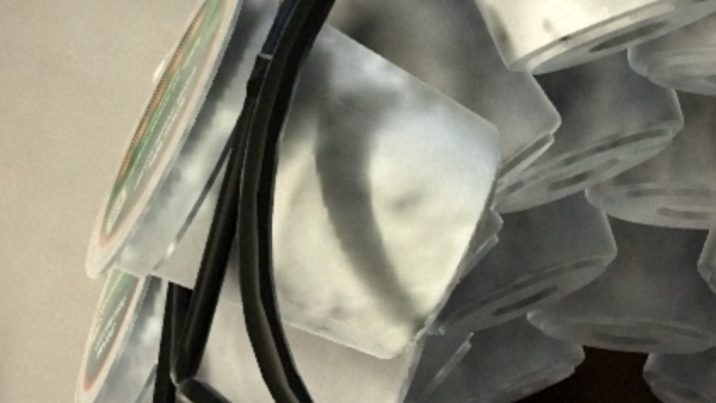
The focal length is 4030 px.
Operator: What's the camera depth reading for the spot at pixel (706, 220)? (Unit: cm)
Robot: About 67.1 cm.
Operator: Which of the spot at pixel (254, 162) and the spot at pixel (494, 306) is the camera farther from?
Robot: The spot at pixel (494, 306).
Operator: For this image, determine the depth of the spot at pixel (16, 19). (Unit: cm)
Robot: About 82.2 cm.
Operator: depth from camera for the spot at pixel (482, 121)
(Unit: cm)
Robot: About 55.8 cm.
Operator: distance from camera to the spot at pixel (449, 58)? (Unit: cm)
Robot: About 58.3 cm.
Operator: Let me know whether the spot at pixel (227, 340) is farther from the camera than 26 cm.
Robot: Yes.
